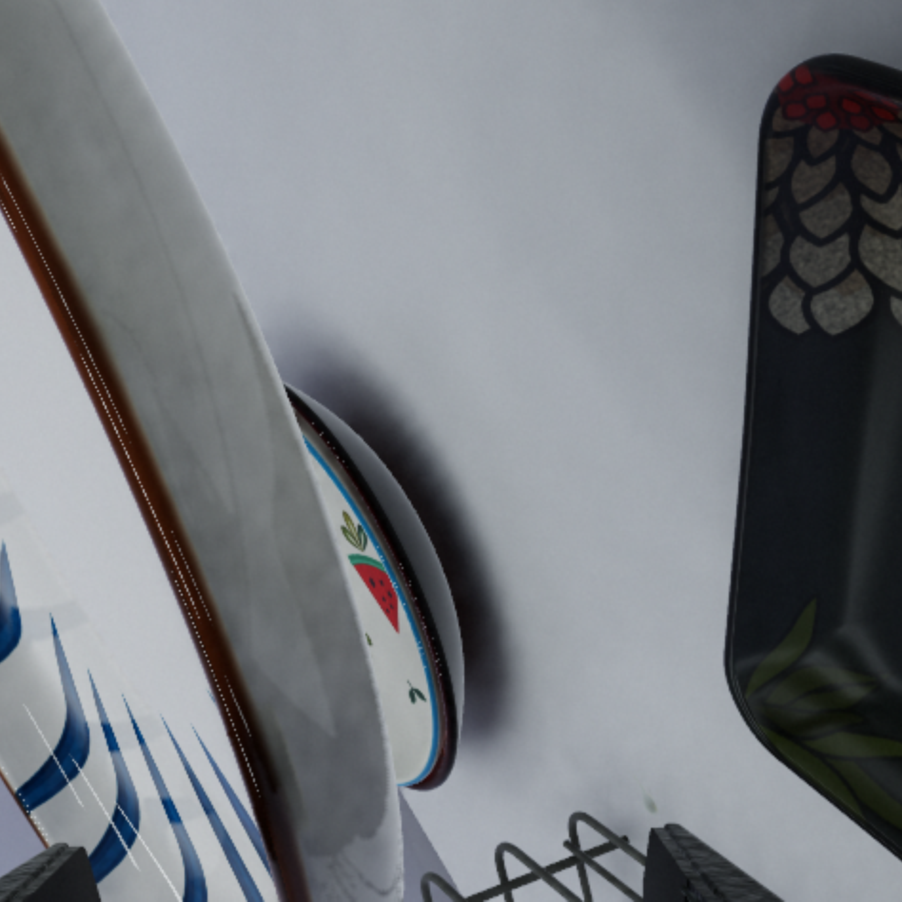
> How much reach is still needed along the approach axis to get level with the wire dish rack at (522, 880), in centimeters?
21.6 centimeters
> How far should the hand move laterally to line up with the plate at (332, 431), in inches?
1.2 inches to the left
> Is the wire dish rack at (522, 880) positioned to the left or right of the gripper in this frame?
right
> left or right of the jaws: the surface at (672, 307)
right
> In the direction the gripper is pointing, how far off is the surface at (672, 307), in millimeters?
234 millimeters
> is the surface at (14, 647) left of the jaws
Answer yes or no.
yes
